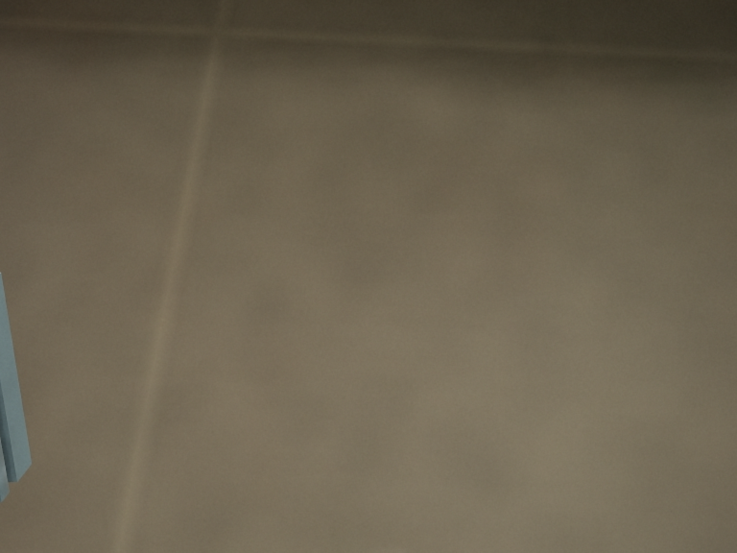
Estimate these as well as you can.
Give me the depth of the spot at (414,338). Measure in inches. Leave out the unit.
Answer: 20.7
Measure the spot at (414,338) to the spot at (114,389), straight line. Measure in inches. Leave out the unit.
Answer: 8.0
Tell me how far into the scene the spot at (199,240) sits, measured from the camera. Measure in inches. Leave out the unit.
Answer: 21.9
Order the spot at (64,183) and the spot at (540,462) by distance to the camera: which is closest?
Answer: spot at (540,462)
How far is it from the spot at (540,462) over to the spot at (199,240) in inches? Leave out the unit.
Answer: 11.1
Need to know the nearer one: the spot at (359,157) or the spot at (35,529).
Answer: spot at (35,529)
